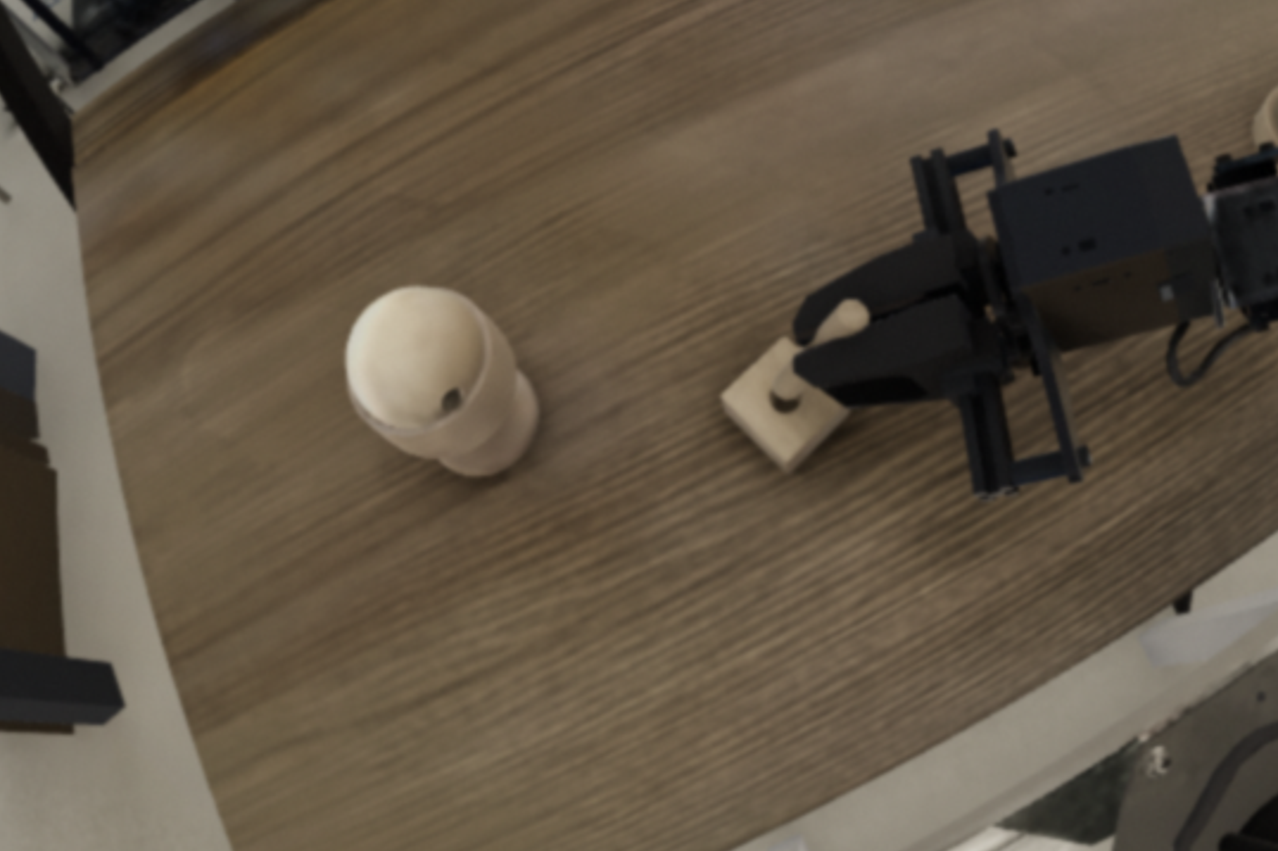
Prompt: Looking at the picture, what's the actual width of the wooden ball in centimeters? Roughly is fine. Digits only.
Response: 4

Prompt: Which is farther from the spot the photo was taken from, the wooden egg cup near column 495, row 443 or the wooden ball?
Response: wooden egg cup

